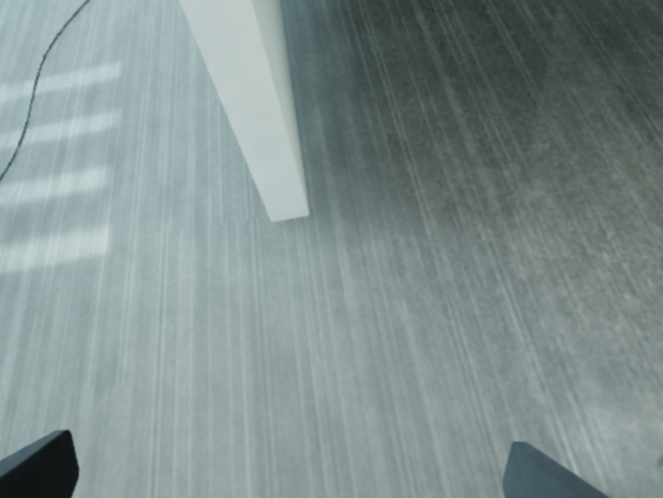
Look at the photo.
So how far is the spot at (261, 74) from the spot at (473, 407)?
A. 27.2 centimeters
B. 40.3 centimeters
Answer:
B. 40.3 centimeters
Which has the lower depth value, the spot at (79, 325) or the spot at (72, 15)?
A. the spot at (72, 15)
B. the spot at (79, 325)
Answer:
B. the spot at (79, 325)
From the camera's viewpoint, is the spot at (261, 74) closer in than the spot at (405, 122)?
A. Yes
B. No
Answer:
A. Yes
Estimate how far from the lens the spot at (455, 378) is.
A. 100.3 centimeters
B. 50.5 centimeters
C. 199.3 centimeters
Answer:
B. 50.5 centimeters
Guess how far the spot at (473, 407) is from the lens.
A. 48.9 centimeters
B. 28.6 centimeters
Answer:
A. 48.9 centimeters
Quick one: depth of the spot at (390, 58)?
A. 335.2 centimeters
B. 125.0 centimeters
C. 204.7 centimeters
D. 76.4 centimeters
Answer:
D. 76.4 centimeters
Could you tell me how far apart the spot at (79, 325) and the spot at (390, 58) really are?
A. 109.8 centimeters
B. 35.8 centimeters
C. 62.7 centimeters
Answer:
C. 62.7 centimeters
